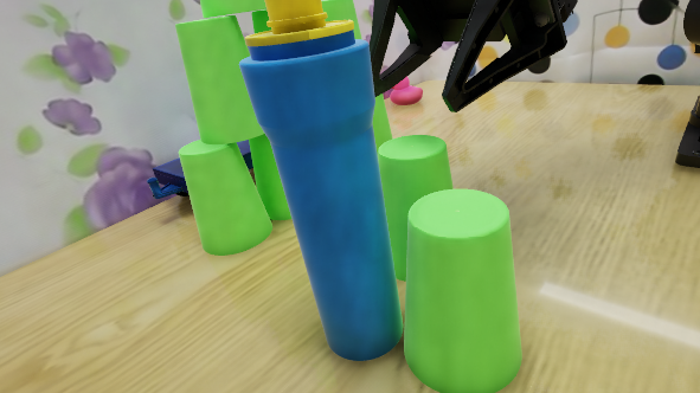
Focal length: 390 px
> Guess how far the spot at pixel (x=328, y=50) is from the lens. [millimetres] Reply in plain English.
The spot at pixel (x=328, y=50) sits 143 mm from the camera.
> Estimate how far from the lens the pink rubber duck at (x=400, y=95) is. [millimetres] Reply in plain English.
The distance between the lens and the pink rubber duck at (x=400, y=95) is 640 mm.
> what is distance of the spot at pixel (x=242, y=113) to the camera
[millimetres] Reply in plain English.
The photo places the spot at pixel (x=242, y=113) at a depth of 301 mm.
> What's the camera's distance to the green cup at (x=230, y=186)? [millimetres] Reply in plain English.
Measured from the camera, the green cup at (x=230, y=186) is 309 mm away.
